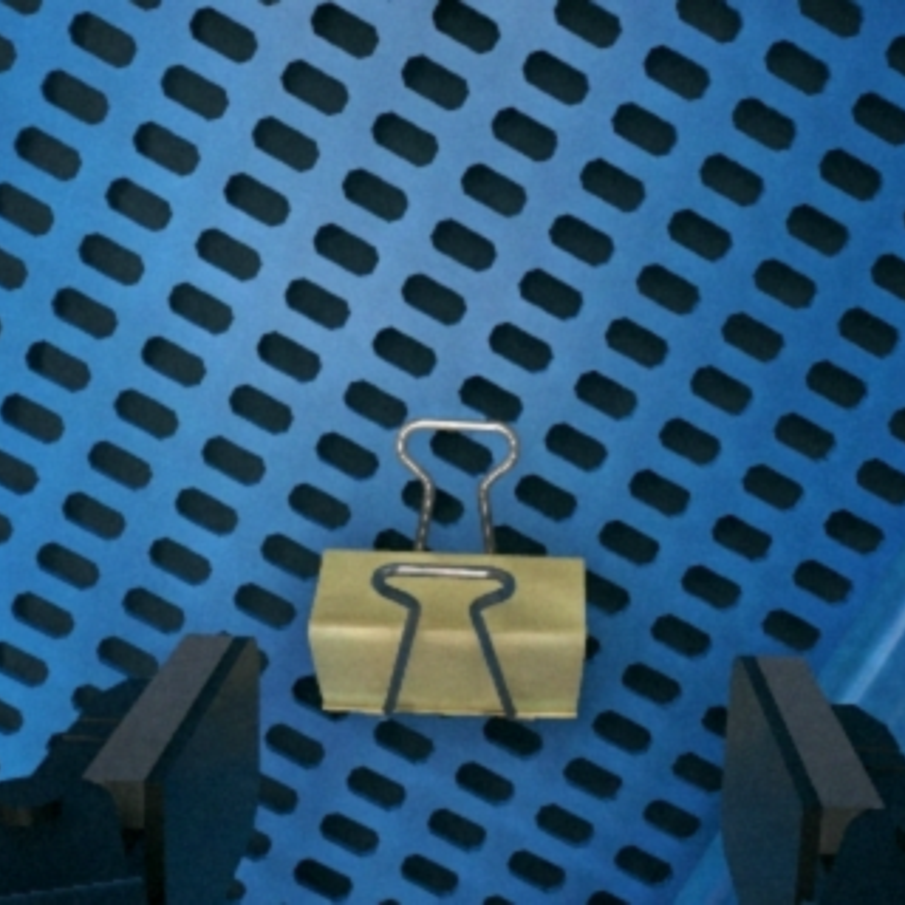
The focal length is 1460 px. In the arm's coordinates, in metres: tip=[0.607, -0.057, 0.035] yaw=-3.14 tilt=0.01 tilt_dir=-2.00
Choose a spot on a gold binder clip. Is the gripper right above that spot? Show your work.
Gold binder clip: at (408, 626)
Going straight down, the gripper lands at: (495, 670)
Offset right in the image ≈ -0.009 m
Offset up in the image ≈ 0.008 m
Image right, in the arm's axes = (cos(yaw), sin(yaw)) = (cos(-3.14), sin(-3.14)) = (-1.000, -0.002)
Image up, in the arm's axes = (-sin(yaw), cos(yaw)) = (0.002, -1.000)
Move = offset right · image right + offset up · image up = -0.009 · (-1.000, -0.002) + 0.008 · (0.002, -1.000) = (0.009, -0.008) m
Target = tip + move = (0.607, -0.057) + (0.009, -0.008) = (0.616, -0.065) m
Distance to move = √(0.009² + (-0.008)²) = 0.012 m
Lined up (within 0.02 m)? 0.012 < 0.02, so yes
